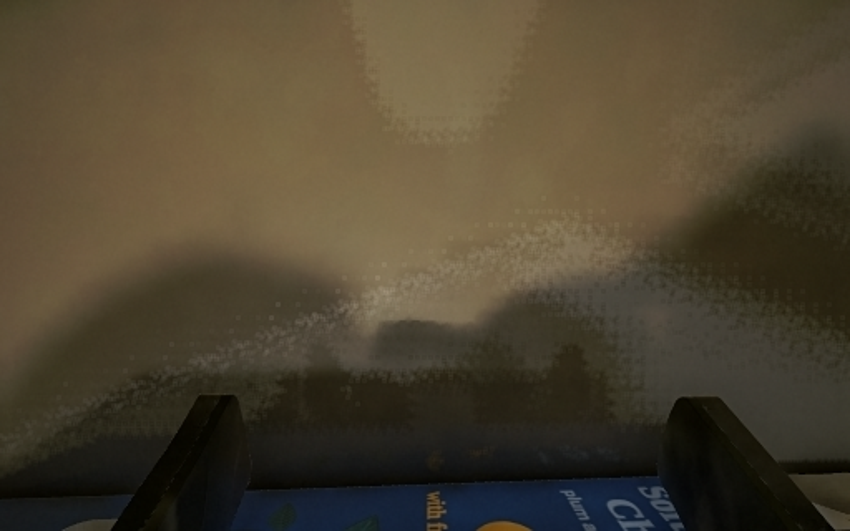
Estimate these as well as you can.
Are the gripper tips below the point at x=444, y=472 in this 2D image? No
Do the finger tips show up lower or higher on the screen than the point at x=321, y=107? Lower
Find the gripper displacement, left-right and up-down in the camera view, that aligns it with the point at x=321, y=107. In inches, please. Left 1.4 inches, up 2.3 inches
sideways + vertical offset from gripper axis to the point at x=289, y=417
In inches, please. Left 1.8 inches, down 0.8 inches
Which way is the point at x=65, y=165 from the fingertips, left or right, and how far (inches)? Left 4.4 inches
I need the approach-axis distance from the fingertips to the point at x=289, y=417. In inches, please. About 0.6 inches
